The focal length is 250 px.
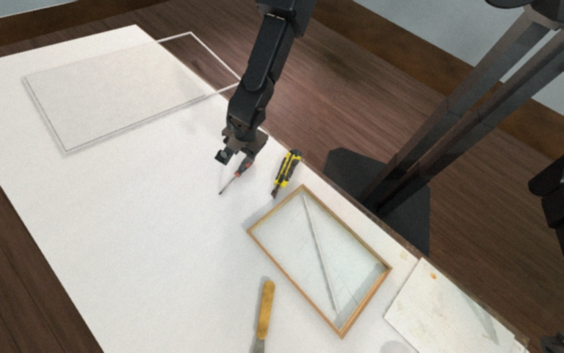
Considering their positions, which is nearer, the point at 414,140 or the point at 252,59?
the point at 252,59

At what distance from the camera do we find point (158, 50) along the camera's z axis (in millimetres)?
952

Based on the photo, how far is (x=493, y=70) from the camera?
0.603 meters

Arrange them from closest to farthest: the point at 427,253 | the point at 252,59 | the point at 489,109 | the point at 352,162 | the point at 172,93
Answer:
1. the point at 252,59
2. the point at 489,109
3. the point at 172,93
4. the point at 427,253
5. the point at 352,162

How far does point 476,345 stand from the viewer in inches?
22.18

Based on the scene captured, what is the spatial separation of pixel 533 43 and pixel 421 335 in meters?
0.693

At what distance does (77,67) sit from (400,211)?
1.493 m

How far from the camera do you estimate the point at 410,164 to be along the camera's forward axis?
0.926 m

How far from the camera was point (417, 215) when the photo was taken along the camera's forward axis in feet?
4.194

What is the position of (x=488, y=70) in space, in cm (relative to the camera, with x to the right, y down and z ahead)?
(51.1, -26.0, 60.7)

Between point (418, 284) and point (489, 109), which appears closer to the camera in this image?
point (418, 284)

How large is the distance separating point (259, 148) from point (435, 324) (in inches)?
23.06

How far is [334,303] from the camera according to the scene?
1.843 ft

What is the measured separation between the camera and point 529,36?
53.2cm

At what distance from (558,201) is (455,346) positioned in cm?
42.9

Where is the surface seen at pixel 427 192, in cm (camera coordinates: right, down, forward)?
(80.6, 8.8, 136.6)

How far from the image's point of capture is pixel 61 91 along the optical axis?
77.7cm

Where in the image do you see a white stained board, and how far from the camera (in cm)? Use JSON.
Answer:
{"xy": [443, 309], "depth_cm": 59.5}

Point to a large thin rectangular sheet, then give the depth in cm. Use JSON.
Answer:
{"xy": [84, 112], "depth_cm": 74.8}
